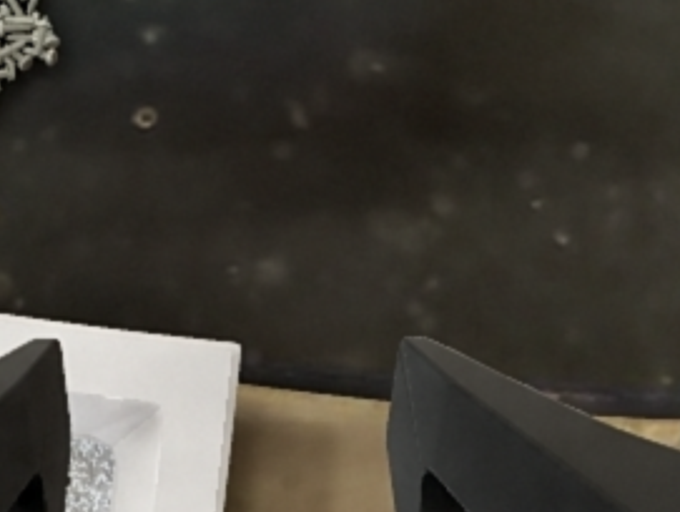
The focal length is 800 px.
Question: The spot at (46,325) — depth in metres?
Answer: I'd say 0.135 m.

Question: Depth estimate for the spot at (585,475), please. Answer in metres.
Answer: 0.044 m.

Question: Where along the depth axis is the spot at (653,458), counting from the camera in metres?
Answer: That's 0.046 m.

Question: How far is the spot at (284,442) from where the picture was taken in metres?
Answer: Close to 0.163 m.

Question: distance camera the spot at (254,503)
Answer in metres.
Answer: The spot at (254,503) sits about 0.161 m away.

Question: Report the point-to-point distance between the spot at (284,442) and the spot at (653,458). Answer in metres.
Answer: Close to 0.124 m.

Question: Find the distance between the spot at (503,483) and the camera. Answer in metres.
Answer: 0.054 m from the camera.

